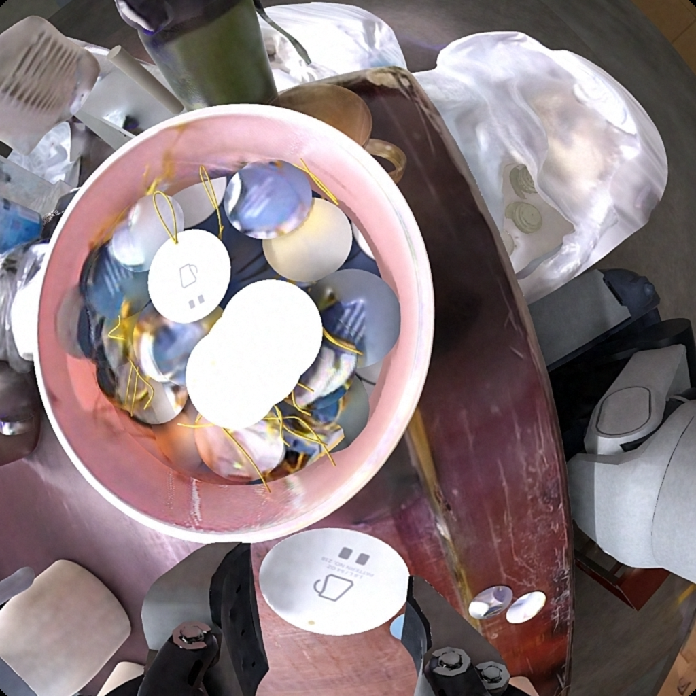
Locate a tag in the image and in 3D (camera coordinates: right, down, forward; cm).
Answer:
(362,598), at (0.5, 8.7, 9.4)

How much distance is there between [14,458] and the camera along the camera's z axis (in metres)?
0.23

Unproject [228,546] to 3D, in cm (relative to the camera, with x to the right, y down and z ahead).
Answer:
(-3.2, 5.3, 7.4)

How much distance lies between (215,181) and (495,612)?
486mm

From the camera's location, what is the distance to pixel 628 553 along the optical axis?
26.1 cm

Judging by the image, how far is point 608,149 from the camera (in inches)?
13.79

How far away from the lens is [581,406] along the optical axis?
0.69 meters

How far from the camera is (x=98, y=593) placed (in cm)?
25.0

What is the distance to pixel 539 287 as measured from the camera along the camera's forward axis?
39.8 centimetres

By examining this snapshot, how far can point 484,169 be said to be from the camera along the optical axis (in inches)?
14.24

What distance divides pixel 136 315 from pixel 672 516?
1.698 ft

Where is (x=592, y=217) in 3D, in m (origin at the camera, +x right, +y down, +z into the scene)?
(0.352, -0.188, 0.368)

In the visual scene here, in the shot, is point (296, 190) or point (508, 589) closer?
point (296, 190)

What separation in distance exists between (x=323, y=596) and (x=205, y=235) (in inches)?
6.99

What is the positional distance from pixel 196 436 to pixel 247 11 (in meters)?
0.24

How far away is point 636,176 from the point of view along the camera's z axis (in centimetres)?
34.4

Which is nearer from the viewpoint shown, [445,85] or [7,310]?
[7,310]

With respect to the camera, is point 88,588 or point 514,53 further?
point 514,53

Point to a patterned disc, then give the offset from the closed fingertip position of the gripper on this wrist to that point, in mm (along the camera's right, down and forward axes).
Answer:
(494,601), offset (165, 195, 172)
